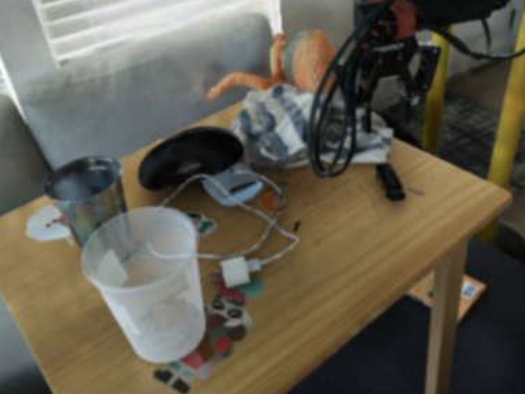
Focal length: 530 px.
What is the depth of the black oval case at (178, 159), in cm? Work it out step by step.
Real span ≈ 15.8 cm
Edge pixels: (138, 173), (240, 139)
Apparent span = √((240 - 138)² + (173 - 139)²) = 108 px
Depth = focal length × real span / apparent span = 530 × 15.8 / 108 = 77.5 cm
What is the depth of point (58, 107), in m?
1.561
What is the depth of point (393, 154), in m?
0.827
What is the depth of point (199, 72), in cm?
171.2
